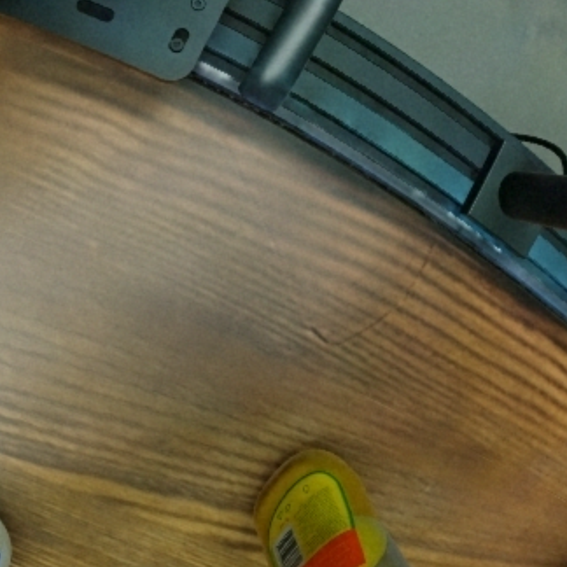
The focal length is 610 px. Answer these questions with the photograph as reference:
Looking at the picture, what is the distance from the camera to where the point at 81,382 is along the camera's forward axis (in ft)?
0.907

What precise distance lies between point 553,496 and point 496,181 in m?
0.221

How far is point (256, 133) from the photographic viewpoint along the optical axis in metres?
0.273

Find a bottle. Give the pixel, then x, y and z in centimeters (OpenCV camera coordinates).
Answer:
[352, 557], at (3.1, 10.6, 22.3)

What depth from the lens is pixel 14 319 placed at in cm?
26.2

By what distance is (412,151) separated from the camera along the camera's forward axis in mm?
271

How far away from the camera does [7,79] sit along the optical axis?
0.240 m

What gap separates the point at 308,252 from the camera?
0.952 feet

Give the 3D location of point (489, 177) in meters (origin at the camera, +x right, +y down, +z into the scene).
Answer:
(0.097, -0.051, 0.274)

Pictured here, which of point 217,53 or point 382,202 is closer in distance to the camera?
point 217,53

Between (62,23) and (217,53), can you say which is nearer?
(62,23)

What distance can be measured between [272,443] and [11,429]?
13.5cm

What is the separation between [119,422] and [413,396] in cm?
15.7

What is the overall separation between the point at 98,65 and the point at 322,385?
0.188 meters

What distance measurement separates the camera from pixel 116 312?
0.274 meters

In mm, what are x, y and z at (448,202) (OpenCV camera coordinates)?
(81, -41, 287)

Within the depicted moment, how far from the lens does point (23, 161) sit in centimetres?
25.0

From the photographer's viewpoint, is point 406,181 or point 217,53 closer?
point 217,53
